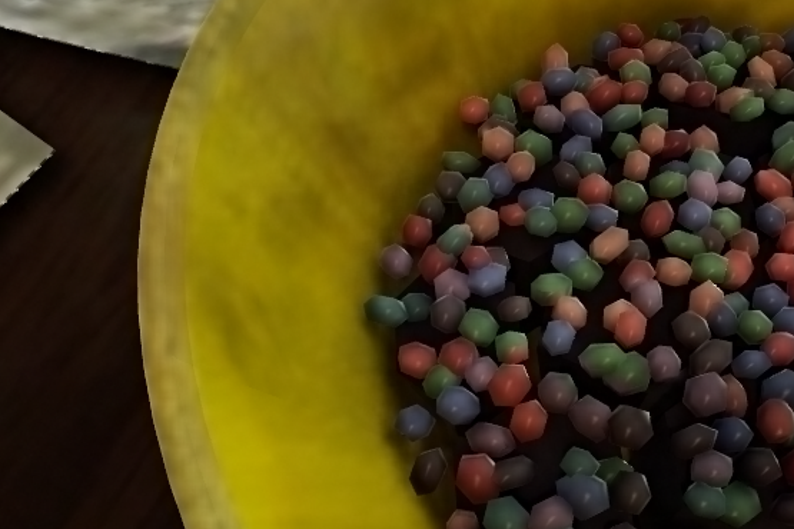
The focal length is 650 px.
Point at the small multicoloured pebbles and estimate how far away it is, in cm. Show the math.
Pixel: (538, 488)
Opposite edges: (455, 480), (649, 499)
Apparent size = √((649 − 455)² + (499 − 480)²) = 195 px
Actual size ≈ 2.6 cm
Distance from the camera = focal length × actual size ÷ apparent size = 650 × 2.6 ÷ 195 = 8.7 cm
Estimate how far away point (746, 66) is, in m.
0.133
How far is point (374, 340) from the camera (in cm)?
10.1
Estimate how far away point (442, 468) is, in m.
0.090
